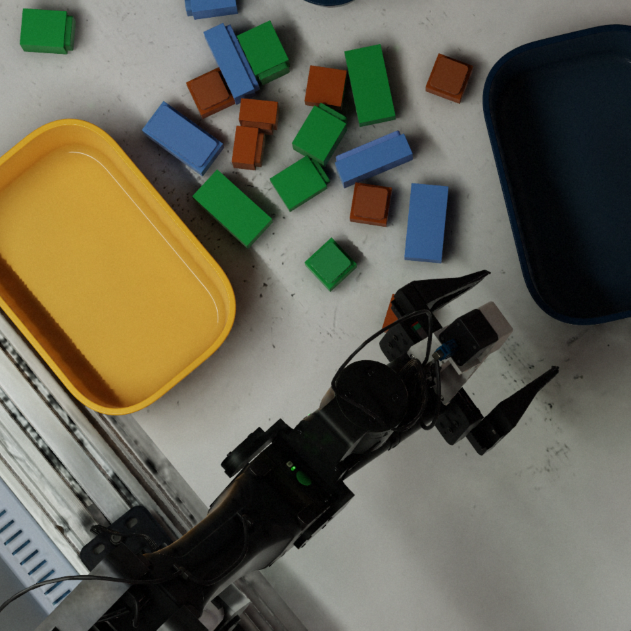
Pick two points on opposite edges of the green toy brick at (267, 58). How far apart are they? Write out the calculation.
Actual size ≈ 5.0 cm
Endpoints: (253, 28), (277, 78)
Size in pixels = √((277 - 253)² + (78 - 28)²) = 55 px
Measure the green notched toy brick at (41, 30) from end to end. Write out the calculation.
Actual size ≈ 4.8 cm
Endpoints: (21, 29), (74, 33)
Size in pixels = √((74 - 21)² + (33 - 29)²) = 53 px
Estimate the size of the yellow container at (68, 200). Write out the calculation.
Actual size ≈ 24.5 cm
Endpoints: (2, 155), (185, 377)
Size in pixels = √((185 - 2)² + (377 - 155)²) = 288 px
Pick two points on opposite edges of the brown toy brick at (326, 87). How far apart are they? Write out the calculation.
Actual size ≈ 3.2 cm
Endpoints: (307, 85), (344, 90)
Size in pixels = √((344 - 307)² + (90 - 85)²) = 37 px
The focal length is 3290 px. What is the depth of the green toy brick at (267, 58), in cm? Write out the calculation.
Depth = focal length × actual size / size in pixels = 3290 × 5.0 / 55 = 299.1 cm
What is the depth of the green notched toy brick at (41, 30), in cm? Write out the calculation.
Depth = focal length × actual size / size in pixels = 3290 × 4.8 / 53 = 298.0 cm
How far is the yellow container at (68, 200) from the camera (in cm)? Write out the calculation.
Depth = focal length × actual size / size in pixels = 3290 × 24.5 / 288 = 279.9 cm
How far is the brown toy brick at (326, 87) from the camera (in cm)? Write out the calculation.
Depth = focal length × actual size / size in pixels = 3290 × 3.2 / 37 = 284.5 cm
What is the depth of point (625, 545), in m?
2.77
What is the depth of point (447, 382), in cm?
259.3
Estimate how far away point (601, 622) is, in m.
2.77
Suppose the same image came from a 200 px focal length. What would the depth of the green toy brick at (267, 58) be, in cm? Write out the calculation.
Depth = focal length × actual size / size in pixels = 200 × 5.0 / 55 = 18.2 cm
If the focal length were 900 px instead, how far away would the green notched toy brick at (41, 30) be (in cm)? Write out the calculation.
Depth = focal length × actual size / size in pixels = 900 × 4.8 / 53 = 81.5 cm
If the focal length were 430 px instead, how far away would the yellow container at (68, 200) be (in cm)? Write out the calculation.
Depth = focal length × actual size / size in pixels = 430 × 24.5 / 288 = 36.6 cm
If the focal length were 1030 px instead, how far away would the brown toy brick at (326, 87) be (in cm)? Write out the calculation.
Depth = focal length × actual size / size in pixels = 1030 × 3.2 / 37 = 89.1 cm
